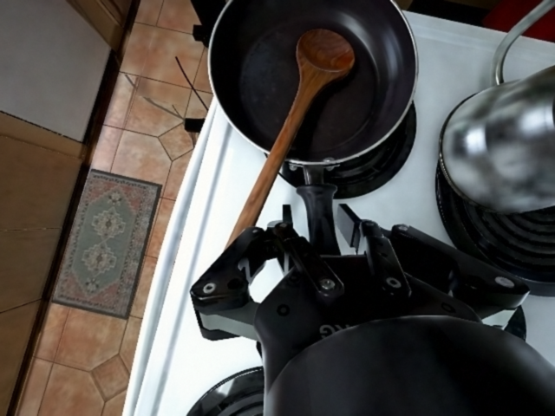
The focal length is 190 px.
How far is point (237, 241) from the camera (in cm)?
10.8
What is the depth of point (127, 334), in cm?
107.7
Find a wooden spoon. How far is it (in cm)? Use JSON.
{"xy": [317, 72], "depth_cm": 19.0}
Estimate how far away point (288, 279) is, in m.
0.084
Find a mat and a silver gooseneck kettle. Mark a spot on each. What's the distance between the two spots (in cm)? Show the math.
Mat: pixel (102, 288), depth ≈ 109.0 cm
Silver gooseneck kettle: pixel (487, 135), depth ≈ 17.4 cm
Difference across the image ≈ 133.1 cm
Depth difference = 109.0 - 17.4 = 91.6 cm
Total distance = sqrt(difference across the image^2 + depth difference^2) = sqrt(133.1^2 + 91.6^2) = 161.6 cm
